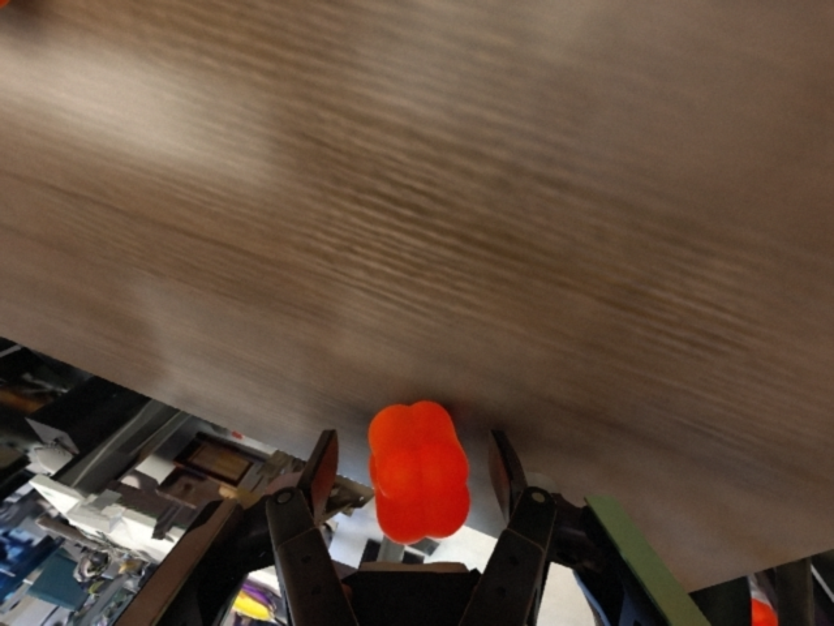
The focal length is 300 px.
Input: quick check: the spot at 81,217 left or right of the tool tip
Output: I'd say left.
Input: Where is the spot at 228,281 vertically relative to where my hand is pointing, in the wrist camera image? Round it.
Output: Moving 3 in up aligns it.
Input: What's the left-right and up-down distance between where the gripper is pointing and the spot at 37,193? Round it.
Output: Roughly 7 in left and 5 in up.
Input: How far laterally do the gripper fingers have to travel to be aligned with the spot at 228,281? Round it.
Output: My estimate is 4 in left.
